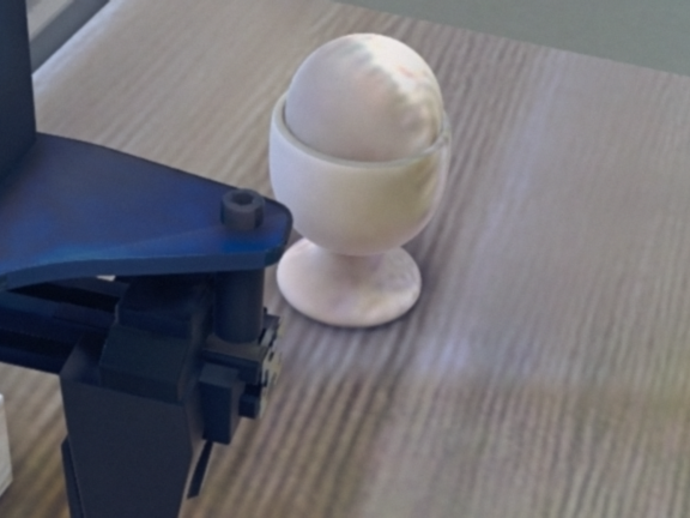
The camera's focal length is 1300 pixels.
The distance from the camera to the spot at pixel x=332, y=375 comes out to 351 millimetres.
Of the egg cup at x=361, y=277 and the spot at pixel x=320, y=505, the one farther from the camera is the egg cup at x=361, y=277.
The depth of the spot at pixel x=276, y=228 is 160 millimetres.
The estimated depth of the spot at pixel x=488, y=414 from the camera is 344 millimetres.
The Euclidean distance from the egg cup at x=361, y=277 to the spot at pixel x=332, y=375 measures 32 millimetres.
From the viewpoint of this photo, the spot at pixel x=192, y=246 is 156 millimetres away.
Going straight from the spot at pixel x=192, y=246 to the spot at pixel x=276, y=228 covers 11 millimetres.
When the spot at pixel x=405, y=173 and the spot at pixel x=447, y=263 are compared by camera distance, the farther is the spot at pixel x=447, y=263.
